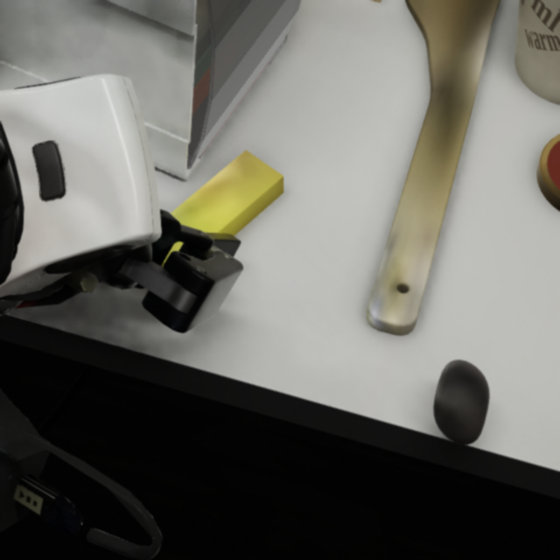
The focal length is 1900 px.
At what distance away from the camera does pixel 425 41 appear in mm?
1004

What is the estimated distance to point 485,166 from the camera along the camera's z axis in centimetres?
95.6

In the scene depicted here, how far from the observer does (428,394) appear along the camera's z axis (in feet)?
2.849

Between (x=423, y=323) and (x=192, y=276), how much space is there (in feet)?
0.501

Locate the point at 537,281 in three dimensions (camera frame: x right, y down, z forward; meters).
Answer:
(0.124, 0.001, 0.914)

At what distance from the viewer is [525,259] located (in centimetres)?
92.1

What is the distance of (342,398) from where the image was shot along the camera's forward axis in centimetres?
86.3

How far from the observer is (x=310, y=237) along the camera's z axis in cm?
91.9

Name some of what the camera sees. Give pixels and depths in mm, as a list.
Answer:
- wooden spatula (395, 297): 888 mm

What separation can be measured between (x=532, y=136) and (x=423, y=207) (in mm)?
85

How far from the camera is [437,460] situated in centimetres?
87.3

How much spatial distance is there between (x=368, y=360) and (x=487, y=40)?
217 millimetres

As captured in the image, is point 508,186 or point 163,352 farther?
point 508,186

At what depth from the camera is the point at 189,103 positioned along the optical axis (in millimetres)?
890

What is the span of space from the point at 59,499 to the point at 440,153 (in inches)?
12.16

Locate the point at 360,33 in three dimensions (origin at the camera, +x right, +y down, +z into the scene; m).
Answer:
(0.042, -0.130, 1.006)

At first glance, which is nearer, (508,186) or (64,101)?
(64,101)
